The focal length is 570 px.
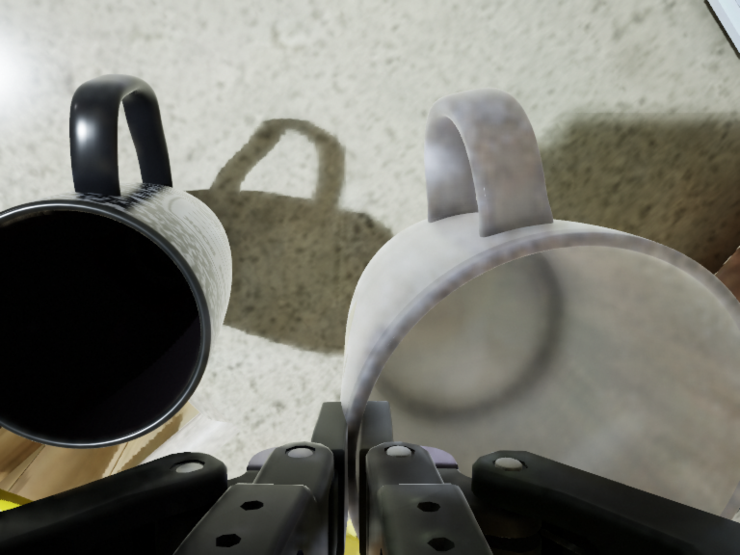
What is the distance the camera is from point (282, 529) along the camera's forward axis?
0.214 ft

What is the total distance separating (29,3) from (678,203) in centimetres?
40.0

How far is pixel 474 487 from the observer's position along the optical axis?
0.312ft

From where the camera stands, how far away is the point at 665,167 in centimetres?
36.6

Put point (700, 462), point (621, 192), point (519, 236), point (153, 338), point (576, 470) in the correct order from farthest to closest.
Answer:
point (621, 192) → point (153, 338) → point (700, 462) → point (519, 236) → point (576, 470)

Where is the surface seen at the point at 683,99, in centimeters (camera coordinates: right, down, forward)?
(19.6, -11.1, 35.7)

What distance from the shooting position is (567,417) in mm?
210

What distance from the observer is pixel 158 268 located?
334 mm

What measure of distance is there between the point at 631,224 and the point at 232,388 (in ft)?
0.917

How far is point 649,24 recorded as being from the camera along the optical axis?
13.50 inches

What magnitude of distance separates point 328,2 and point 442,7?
2.58 inches

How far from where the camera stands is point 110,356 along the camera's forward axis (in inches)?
10.22

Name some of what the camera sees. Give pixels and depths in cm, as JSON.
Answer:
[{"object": "tall speckled mug", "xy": [138, 274], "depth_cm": 33.1}]

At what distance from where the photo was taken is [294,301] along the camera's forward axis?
1.169 feet

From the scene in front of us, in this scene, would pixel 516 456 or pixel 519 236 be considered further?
pixel 519 236

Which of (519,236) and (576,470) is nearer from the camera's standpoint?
(576,470)

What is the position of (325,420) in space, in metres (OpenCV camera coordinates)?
(-0.010, 0.033, 0.130)

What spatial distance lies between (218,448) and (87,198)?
23.6 cm
